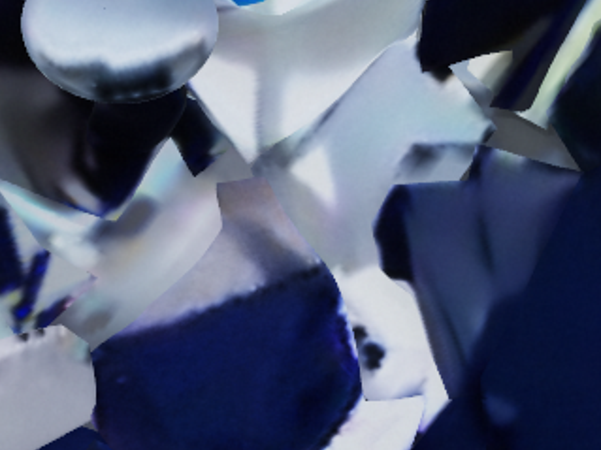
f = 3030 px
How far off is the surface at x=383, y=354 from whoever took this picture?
184 centimeters

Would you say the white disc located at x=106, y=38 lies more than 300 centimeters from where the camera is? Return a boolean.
false

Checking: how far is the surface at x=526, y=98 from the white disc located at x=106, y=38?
30 centimeters

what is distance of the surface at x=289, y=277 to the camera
185 centimeters

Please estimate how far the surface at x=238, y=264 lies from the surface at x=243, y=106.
10 centimeters

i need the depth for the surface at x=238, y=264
185 centimeters

